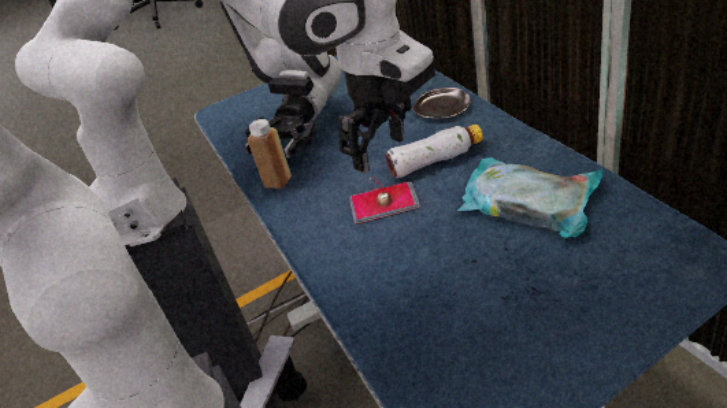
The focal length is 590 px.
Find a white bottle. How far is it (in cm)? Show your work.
Pixel: (441, 148)
Edges: (388, 165), (474, 134)
Apparent size = sqrt((474 - 388)^2 + (165 - 134)^2) = 91 px
Real size: about 19.5 cm
Depth = focal length * real size / apparent size = 590 * 19.5 / 91 = 126.4 cm
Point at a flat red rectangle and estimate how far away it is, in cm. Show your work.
Pixel: (405, 196)
Edges: (351, 210), (416, 193)
Apparent size = sqrt((416 - 351)^2 + (210 - 193)^2) = 67 px
Real size: about 12.9 cm
Depth = focal length * real size / apparent size = 590 * 12.9 / 67 = 113.6 cm
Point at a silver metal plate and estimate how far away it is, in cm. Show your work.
Pixel: (456, 97)
Edges: (414, 103), (470, 103)
Apparent size = 470 - 414 = 56 px
Real size: about 13.7 cm
Depth = focal length * real size / apparent size = 590 * 13.7 / 56 = 144.3 cm
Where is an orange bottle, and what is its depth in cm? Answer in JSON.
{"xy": [263, 148], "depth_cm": 119.4}
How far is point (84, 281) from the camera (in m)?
0.55
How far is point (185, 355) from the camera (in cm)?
78.2
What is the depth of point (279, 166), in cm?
123.2
